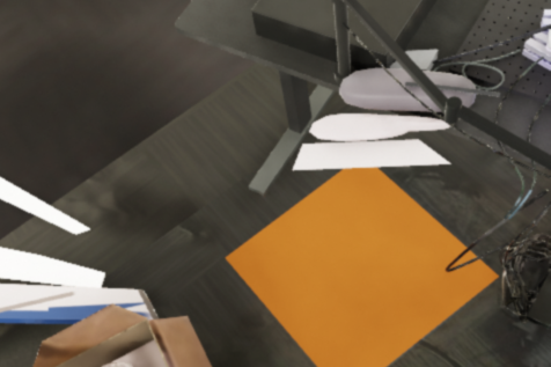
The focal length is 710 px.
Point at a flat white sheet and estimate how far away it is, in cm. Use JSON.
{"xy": [310, 155], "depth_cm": 160.4}
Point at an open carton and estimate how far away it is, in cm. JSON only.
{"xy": [132, 325], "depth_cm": 202.3}
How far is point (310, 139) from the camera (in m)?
2.582
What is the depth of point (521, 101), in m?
1.548
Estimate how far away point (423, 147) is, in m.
1.547
